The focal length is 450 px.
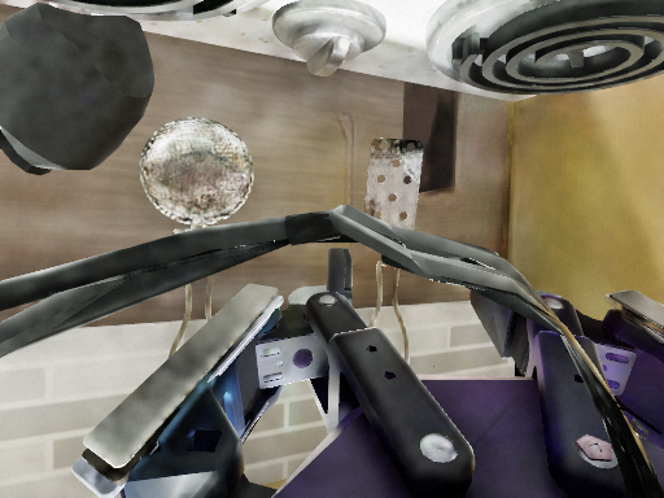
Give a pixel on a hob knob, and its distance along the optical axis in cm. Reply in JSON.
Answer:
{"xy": [322, 60], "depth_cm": 21.5}

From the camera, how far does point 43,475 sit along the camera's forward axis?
0.200m

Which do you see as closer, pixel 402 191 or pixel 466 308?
pixel 402 191

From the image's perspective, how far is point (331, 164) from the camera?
0.279 m

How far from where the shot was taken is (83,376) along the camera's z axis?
20.5 cm

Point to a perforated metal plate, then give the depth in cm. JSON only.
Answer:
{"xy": [391, 183], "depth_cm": 22.6}

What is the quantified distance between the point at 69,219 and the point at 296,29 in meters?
0.142

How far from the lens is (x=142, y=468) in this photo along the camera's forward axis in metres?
0.071

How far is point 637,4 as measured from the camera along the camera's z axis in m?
0.165

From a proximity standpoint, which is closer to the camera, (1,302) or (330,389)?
(1,302)

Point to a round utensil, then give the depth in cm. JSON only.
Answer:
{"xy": [209, 154], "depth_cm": 18.8}

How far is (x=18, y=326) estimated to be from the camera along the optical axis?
48 mm

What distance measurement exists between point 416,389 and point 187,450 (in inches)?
1.63

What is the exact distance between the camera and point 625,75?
227 millimetres

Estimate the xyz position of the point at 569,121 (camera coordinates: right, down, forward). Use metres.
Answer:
(0.157, -0.084, 0.299)

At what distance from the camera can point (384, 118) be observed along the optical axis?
294 mm

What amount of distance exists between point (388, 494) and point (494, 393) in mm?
35

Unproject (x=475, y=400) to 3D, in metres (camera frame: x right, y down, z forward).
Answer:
(0.029, 0.031, 0.092)

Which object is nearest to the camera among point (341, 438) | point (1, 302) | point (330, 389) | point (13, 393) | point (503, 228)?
point (1, 302)

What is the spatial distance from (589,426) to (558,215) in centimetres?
26.0
